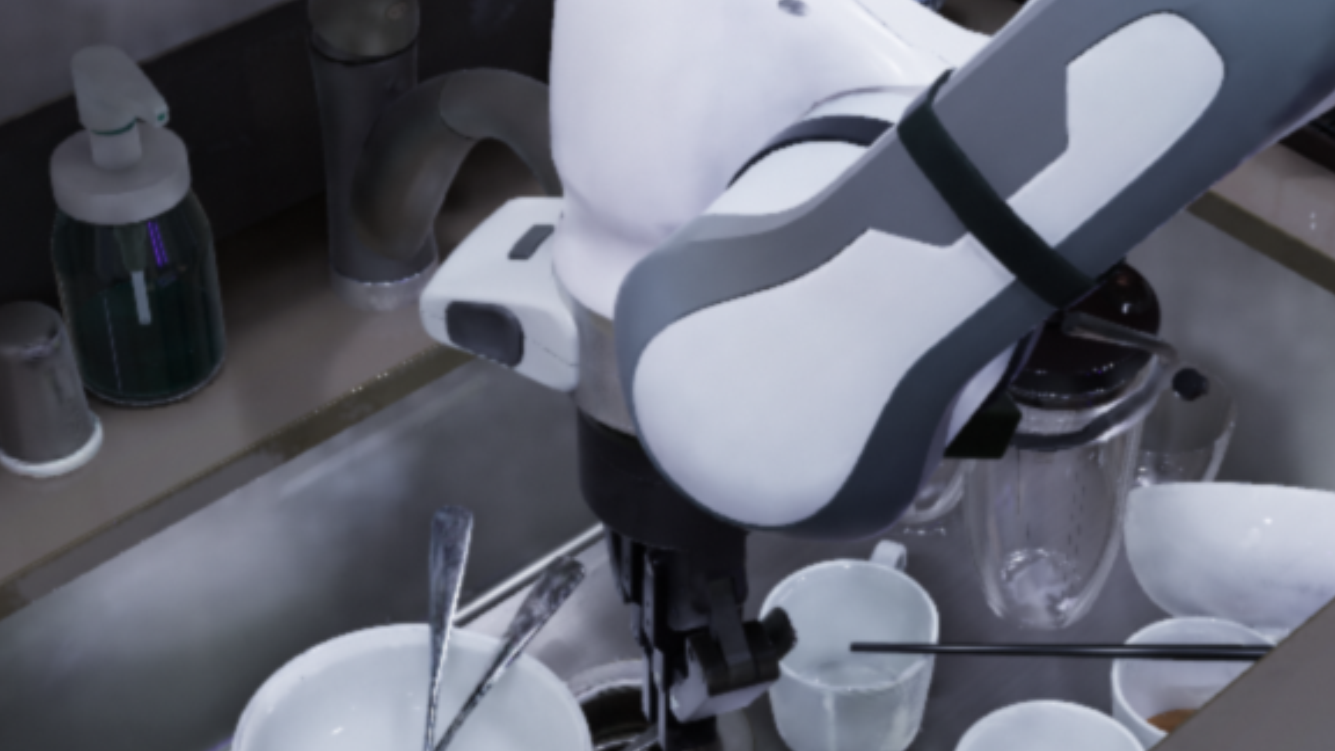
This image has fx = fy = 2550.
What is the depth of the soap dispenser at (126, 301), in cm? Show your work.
Real span ≈ 6.9 cm
Edges: (62, 311), (219, 289)
Apparent span = √((219 − 62)² + (311 − 289)²) = 159 px
Depth = focal length × real span ÷ apparent span = 2550 × 6.9 ÷ 159 = 110.7 cm
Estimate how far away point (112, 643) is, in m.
1.155
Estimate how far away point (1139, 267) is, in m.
1.391
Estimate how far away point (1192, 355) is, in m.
1.387
